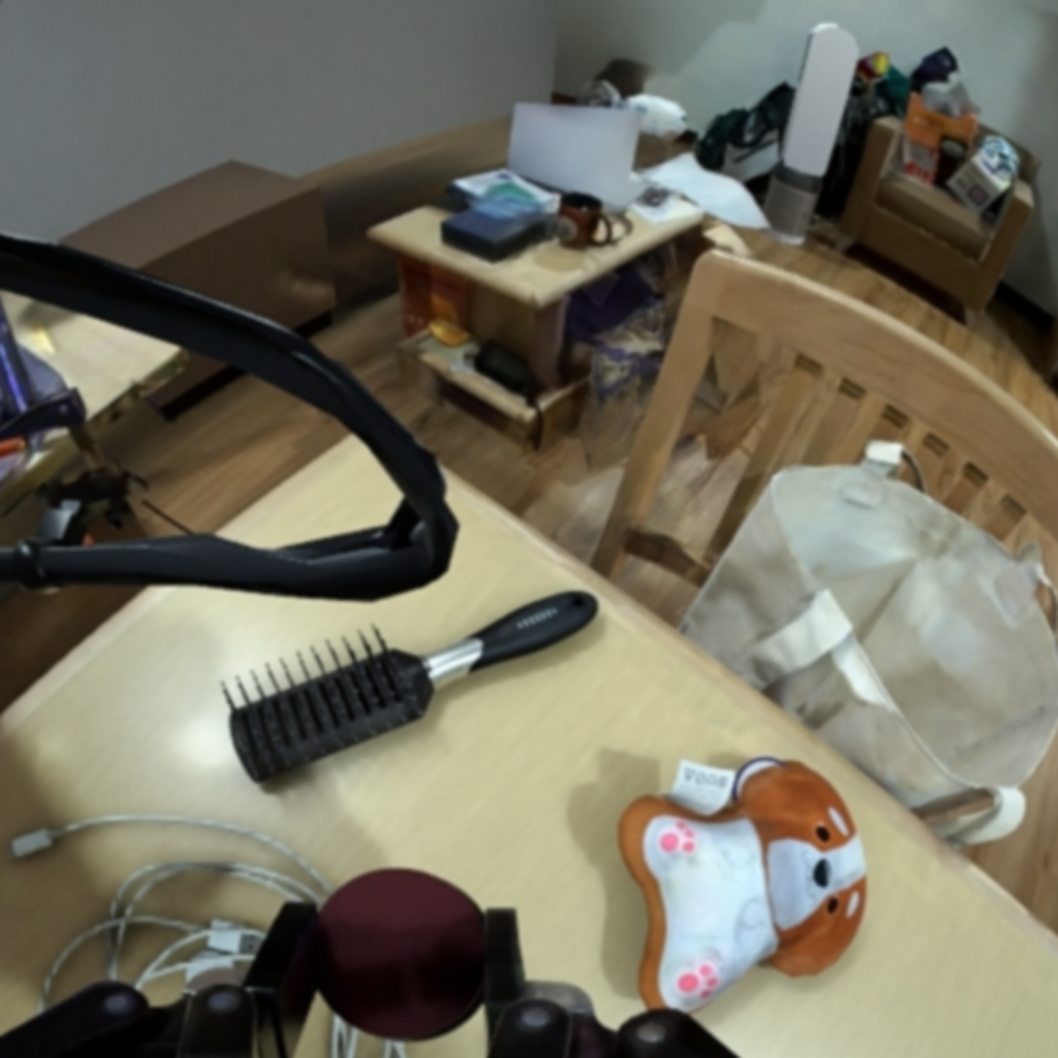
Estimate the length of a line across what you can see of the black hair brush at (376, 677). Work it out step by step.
True span ~ 21.9 cm
Opposite edges: (230, 736), (590, 592)
Span in pixels = sqrt((590 - 230)**2 + (736 - 592)**2) = 388 px
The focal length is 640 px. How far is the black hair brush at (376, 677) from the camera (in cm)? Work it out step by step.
Distance from the camera = focal length * true span / span in pixels = 640 * 21.9 / 388 = 36.1 cm
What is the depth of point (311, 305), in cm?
168.9
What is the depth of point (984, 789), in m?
0.282
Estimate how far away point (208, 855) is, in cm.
30.6
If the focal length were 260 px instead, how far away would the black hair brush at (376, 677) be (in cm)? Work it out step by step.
Distance from the camera = focal length * true span / span in pixels = 260 * 21.9 / 388 = 14.7 cm
